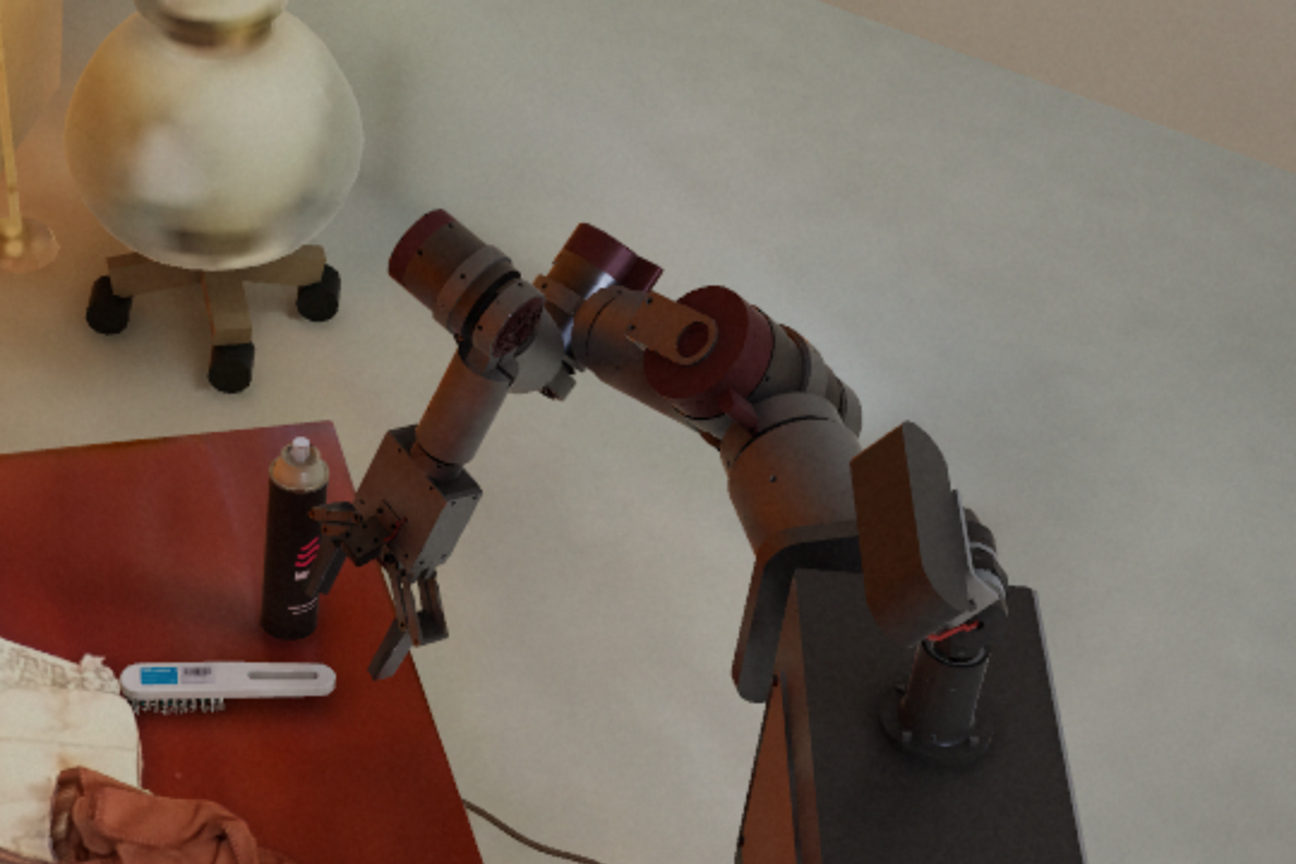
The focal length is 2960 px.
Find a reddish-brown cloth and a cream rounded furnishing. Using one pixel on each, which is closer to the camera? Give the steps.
Reddish-brown cloth: pixel (150, 855), depth: about 230.4 cm
Cream rounded furnishing: pixel (174, 118), depth: about 377.3 cm
Depths: 230.4 < 377.3
Closer: reddish-brown cloth
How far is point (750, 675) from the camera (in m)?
2.071
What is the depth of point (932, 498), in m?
1.737
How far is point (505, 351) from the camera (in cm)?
222.4
